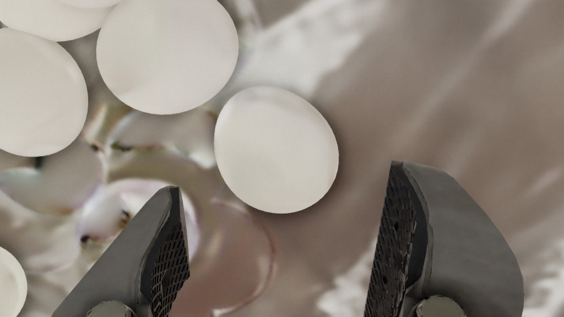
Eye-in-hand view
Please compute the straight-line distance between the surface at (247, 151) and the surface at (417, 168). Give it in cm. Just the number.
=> 6.4
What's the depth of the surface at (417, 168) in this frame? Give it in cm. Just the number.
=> 9.7
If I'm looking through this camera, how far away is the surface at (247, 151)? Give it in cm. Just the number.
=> 14.8
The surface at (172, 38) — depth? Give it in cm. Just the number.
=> 13.6
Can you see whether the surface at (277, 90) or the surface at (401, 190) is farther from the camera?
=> surface at (277, 90)
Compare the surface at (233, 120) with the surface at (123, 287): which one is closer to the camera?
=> surface at (123, 287)
